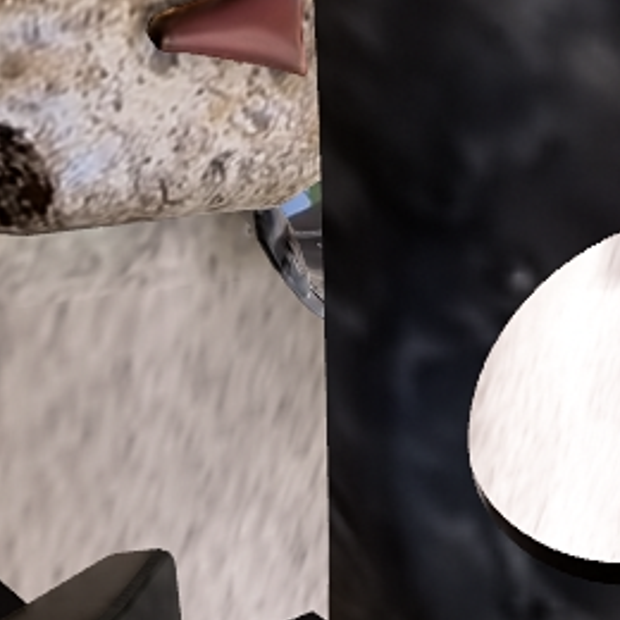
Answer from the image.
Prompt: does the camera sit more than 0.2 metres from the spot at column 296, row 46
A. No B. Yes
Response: B

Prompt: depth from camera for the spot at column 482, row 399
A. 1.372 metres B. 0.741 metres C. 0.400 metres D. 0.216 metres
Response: A

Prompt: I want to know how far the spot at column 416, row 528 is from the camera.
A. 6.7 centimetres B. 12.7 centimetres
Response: B

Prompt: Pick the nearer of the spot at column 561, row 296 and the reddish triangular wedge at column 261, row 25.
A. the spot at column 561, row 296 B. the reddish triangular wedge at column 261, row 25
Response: B

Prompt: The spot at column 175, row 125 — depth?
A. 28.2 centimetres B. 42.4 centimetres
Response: B

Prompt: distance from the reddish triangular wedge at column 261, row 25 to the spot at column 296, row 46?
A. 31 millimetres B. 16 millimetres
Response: B

